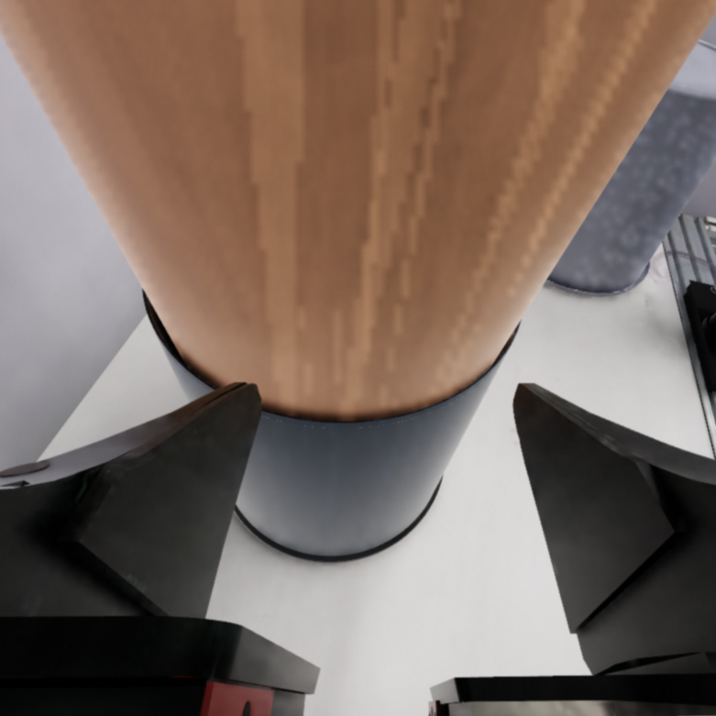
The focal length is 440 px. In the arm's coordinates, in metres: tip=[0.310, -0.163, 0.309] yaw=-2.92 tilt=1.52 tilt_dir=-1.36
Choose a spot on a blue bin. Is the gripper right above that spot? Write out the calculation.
Blue bin: pixel (335, 476)
Spot straight below the gripper: (347, 570)
Error right in the picture ≈ -0.014 m
Error up in the picture ≈ 0.013 m
Picture right, in the arm's axes = (cos(yaw), sin(yaw)) = (cos(-2.92), sin(-2.92)) = (-0.976, -0.220)
Picture up, in the arm's axes = (-sin(yaw), cos(yaw)) = (0.220, -0.976)
Move = error right × picture right + error up × picture up = -0.014 × (-0.976, -0.220) + 0.013 × (0.220, -0.976) = (0.017, -0.010) m
New position = tip + move = (0.310, -0.163) + (0.017, -0.010) = (0.327, -0.173) m
Distance to move = √(0.017² + (-0.010)²) = 0.01972 m
Lined up (within 0.02 m)? 0.01972 < 0.02, so yes
